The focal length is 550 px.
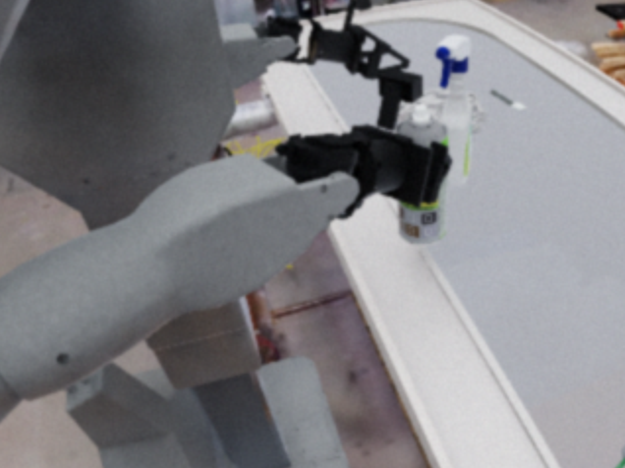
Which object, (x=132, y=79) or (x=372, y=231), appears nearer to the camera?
(x=132, y=79)

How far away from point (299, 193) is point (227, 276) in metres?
0.088

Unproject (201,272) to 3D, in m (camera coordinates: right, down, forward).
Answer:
(-0.086, 0.030, 0.418)

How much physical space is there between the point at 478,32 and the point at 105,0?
3.950ft

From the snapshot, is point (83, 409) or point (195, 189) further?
point (83, 409)

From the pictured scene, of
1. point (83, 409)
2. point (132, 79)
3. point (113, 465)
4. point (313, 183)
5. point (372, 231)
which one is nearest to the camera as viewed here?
point (313, 183)

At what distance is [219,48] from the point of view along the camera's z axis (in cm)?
53.9

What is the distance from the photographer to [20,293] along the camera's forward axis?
36.3cm

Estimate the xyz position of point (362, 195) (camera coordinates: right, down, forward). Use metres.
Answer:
(0.049, -0.038, 0.536)

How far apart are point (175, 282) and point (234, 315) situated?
1.240ft

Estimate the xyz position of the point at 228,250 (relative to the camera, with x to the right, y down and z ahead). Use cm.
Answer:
(-6.5, 1.3, 42.3)

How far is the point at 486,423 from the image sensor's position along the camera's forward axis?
557 millimetres

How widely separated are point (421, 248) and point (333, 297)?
0.996 metres

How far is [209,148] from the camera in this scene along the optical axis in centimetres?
60.7

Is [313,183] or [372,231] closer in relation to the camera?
[313,183]

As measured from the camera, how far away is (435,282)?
0.730 metres

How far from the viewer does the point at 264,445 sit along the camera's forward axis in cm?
108.2

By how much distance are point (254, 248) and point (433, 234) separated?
0.332 metres

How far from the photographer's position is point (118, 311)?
38.5 cm

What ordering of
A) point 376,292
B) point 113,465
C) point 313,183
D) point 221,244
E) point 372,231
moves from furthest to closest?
point 113,465 → point 372,231 → point 376,292 → point 313,183 → point 221,244

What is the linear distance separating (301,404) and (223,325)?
0.593 metres

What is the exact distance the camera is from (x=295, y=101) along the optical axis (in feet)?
3.910

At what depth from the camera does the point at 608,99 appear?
1.054 metres
